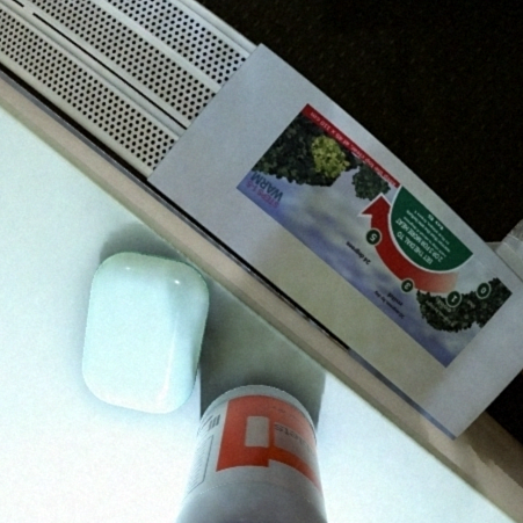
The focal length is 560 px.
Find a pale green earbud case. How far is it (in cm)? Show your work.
Location: (157, 324)
Endpoints: (129, 406), (158, 255)
Apparent size = sqrt((158 - 129)^2 + (406 - 255)^2) = 154 px
True size: about 5.8 cm
Depth = focal length * true size / apparent size = 560 * 5.8 / 154 = 21.1 cm
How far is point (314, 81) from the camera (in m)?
0.900
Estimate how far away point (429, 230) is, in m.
0.373
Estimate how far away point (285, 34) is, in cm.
87.6
